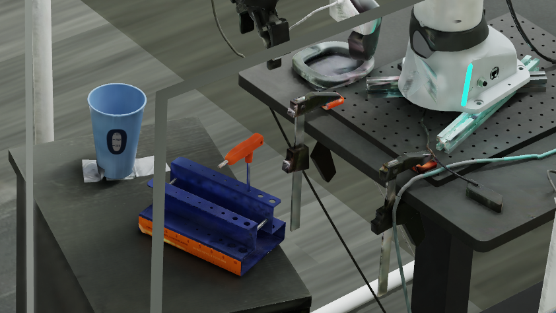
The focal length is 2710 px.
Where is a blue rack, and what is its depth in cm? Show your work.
Pixel: (242, 226)
Endpoints: (202, 258), (237, 179)
Apparent size = sqrt((237 - 202)**2 + (258 - 179)**2) = 86 px
Real size ~ 13.4 cm
Depth = focal length * real size / apparent size = 2710 * 13.4 / 86 = 422.3 cm
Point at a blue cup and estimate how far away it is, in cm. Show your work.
Pixel: (113, 133)
Endpoints: (114, 83), (128, 175)
Apparent size = sqrt((128 - 114)**2 + (175 - 83)**2) = 93 px
Real size ~ 14.7 cm
Depth = focal length * real size / apparent size = 2710 * 14.7 / 93 = 428.4 cm
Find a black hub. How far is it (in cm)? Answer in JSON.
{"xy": [476, 191], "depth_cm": 421.9}
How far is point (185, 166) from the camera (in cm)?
414.0
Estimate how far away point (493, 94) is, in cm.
440.2
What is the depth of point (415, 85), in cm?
437.4
